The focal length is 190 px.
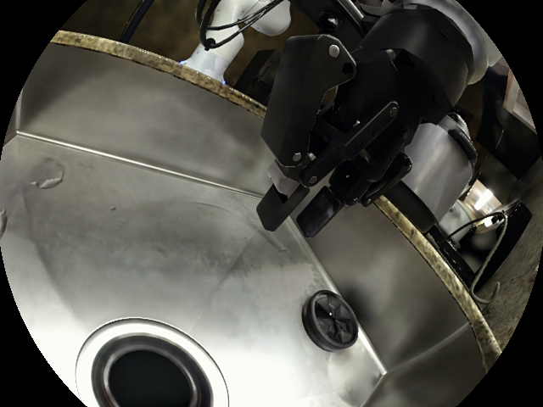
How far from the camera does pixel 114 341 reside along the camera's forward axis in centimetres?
7.6

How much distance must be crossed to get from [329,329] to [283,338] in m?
0.07

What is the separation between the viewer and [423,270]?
0.17 meters

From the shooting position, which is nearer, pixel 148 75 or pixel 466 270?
pixel 148 75

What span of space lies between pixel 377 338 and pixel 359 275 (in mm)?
102

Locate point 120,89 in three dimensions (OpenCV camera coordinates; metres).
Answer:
(-0.189, -0.143, 0.153)

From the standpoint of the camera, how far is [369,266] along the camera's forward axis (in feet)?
0.76

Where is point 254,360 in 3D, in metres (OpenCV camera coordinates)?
(-0.015, 0.138, 0.126)

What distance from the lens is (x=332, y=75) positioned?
0.06 meters

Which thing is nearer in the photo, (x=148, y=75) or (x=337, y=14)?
(x=337, y=14)

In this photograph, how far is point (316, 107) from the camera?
66mm

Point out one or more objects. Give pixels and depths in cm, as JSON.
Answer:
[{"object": "black sink stopper", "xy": [320, 315], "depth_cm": 20.0}]

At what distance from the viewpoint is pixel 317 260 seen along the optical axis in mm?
298

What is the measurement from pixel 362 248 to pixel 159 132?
0.33 m

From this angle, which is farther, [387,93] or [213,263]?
[213,263]

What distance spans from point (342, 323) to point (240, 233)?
19.0cm

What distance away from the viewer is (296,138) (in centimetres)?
7.3

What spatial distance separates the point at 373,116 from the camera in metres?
0.08
